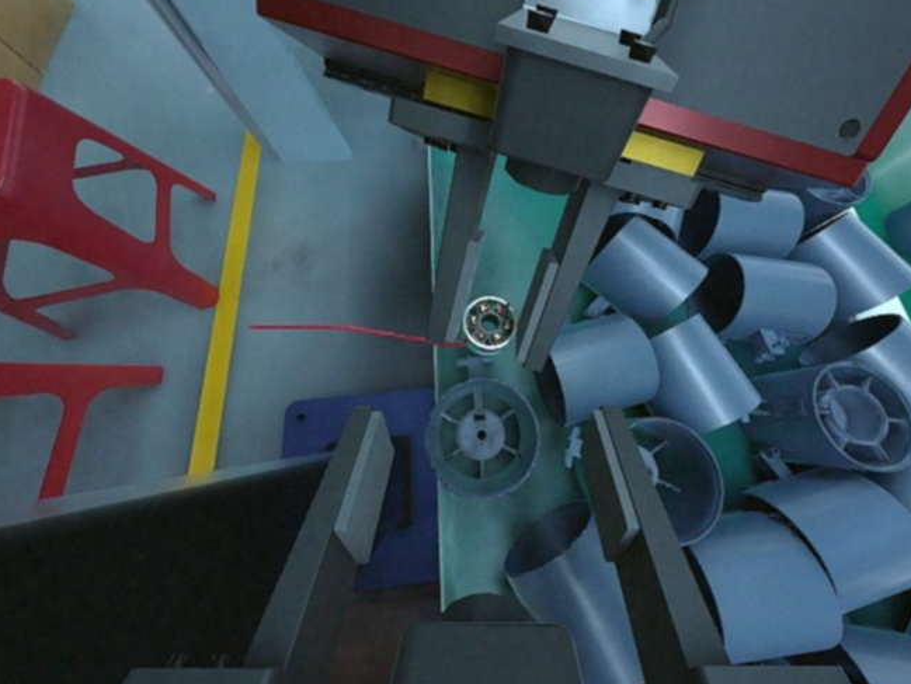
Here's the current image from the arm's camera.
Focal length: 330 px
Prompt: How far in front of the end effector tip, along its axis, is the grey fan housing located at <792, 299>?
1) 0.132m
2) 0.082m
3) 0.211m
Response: 2) 0.082m

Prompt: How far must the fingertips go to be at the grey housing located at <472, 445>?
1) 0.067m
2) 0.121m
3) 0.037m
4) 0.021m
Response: 1) 0.067m

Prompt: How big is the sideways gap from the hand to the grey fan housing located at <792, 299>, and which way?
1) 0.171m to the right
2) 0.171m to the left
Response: 1) 0.171m to the right

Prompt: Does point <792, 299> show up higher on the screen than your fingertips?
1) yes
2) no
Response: 1) yes

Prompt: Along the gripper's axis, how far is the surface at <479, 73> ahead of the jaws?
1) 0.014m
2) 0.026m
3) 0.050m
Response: 2) 0.026m

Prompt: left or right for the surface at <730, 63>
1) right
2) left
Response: 1) right

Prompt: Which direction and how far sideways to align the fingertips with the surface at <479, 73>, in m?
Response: 0.002m to the left

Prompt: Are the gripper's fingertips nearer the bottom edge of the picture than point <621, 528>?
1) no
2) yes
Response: 1) no

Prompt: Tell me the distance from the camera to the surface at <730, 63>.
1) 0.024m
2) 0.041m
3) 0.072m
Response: 3) 0.072m

